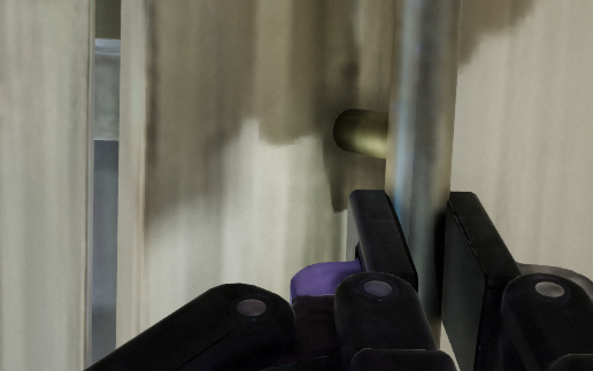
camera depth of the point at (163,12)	16 centimetres
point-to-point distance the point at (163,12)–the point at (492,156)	8 centimetres
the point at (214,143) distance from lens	17 centimetres
